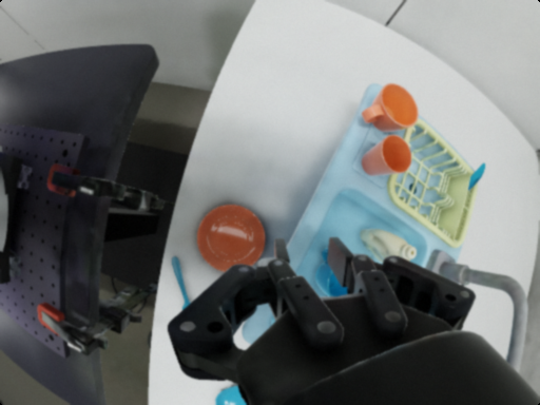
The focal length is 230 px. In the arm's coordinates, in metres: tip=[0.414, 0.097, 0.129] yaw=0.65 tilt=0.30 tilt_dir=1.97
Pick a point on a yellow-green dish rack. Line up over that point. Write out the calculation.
Yellow-green dish rack: at (454, 218)
Where the gripper would land: (274, 233)
Error right in the picture ≈ 0.275 m
Error up in the picture ≈ 0.012 m
Picture right, in the arm's axes = (cos(yaw), sin(yaw)) = (cos(0.65), sin(0.65)) = (0.796, 0.605)
Picture up, in the arm's axes = (-sin(yaw), cos(yaw)) = (-0.605, 0.796)
Move = error right * picture right + error up * picture up = 0.275 * (0.796, 0.605) + 0.012 * (-0.605, 0.796) = (0.212, 0.176) m
Goal = tip + move = (0.414, 0.097) + (0.212, 0.176) = (0.626, 0.273) m
Length of the move = sqrt(0.212^2 + 0.176^2) = 0.276 m
Lined up already (within 0.02 m)? 0.276 >= 0.02, so no
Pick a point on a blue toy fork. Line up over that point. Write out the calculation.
Blue toy fork: at (177, 272)
Where the gripper would land: (274, 233)
Error right in the picture ≈ -0.148 m
Error up in the picture ≈ -0.059 m
Picture right, in the arm's axes = (cos(yaw), sin(yaw)) = (cos(0.65), sin(0.65)) = (0.796, 0.605)
Picture up, in the arm's axes = (-sin(yaw), cos(yaw)) = (-0.605, 0.796)
Move = error right * picture right + error up * picture up = -0.148 * (0.796, 0.605) + (-0.059) * (-0.605, 0.796) = (-0.082, -0.137) m
Goal = tip + move = (0.414, 0.097) + (-0.082, -0.137) = (0.332, -0.040) m
Length of the move = sqrt((-0.082)^2 + (-0.137)^2) = 0.160 m
Lined up already (within 0.02 m)? 0.160 >= 0.02, so no
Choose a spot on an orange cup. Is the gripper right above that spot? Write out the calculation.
Orange cup: at (401, 115)
Where the gripper would land: (274, 233)
Error right in the picture ≈ 0.157 m
Error up in the picture ≈ 0.152 m
Picture right, in the arm's axes = (cos(yaw), sin(yaw)) = (cos(0.65), sin(0.65)) = (0.796, 0.605)
Picture up, in the arm's axes = (-sin(yaw), cos(yaw)) = (-0.605, 0.796)
Move = error right * picture right + error up * picture up = 0.157 * (0.796, 0.605) + 0.152 * (-0.605, 0.796) = (0.033, 0.216) m
Goal = tip + move = (0.414, 0.097) + (0.033, 0.216) = (0.447, 0.313) m
Length of the move = sqrt(0.033^2 + 0.216^2) = 0.219 m
Lined up (within 0.02 m)? 0.219 >= 0.02, so no
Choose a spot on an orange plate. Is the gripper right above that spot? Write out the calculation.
Orange plate: at (216, 234)
Where the gripper would land: (274, 233)
Error right in the picture ≈ -0.086 m
Error up in the picture ≈ 0.000 m
Picture right, in the arm's axes = (cos(yaw), sin(yaw)) = (cos(0.65), sin(0.65)) = (0.796, 0.605)
Picture up, in the arm's axes = (-sin(yaw), cos(yaw)) = (-0.605, 0.796)
Move = error right * picture right + error up * picture up = -0.086 * (0.796, 0.605) + 0.000 * (-0.605, 0.796) = (-0.068, -0.052) m
Goal = tip + move = (0.414, 0.097) + (-0.068, -0.052) = (0.346, 0.045) m
Length of the move = sqrt((-0.068)^2 + (-0.052)^2) = 0.086 m
Lined up (within 0.02 m)? 0.086 >= 0.02, so no
